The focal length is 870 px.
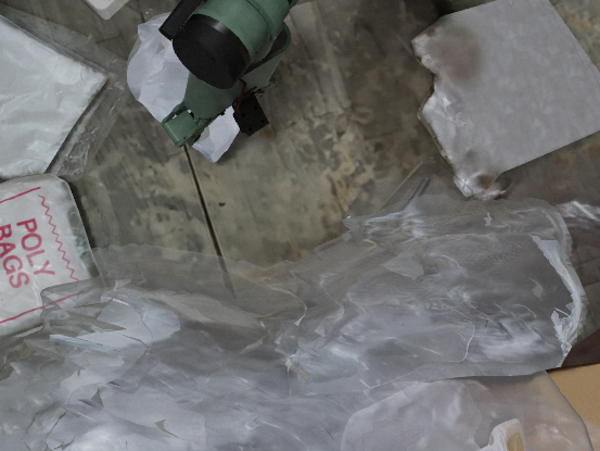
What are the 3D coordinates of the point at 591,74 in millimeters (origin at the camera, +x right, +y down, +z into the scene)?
(367, -190, 1101)

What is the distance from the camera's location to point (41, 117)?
102.0 cm

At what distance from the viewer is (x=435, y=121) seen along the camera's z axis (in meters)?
1.08

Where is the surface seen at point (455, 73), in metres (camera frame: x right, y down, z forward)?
(0.192, -0.188, 1.081)

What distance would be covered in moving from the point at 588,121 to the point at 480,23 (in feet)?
0.60

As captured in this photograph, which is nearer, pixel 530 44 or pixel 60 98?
pixel 60 98

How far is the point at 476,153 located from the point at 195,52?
525 millimetres

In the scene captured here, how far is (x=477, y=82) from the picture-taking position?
3.555ft

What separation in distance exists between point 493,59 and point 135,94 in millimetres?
442

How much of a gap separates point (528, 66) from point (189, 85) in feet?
1.56

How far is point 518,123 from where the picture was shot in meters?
1.08

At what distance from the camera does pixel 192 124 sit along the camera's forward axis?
0.92m

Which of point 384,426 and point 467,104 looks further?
point 467,104

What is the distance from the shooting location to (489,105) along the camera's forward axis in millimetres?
1082

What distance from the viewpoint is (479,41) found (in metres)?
1.09

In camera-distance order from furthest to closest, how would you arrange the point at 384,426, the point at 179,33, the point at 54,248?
the point at 54,248 > the point at 384,426 > the point at 179,33

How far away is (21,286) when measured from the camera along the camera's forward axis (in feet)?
3.18
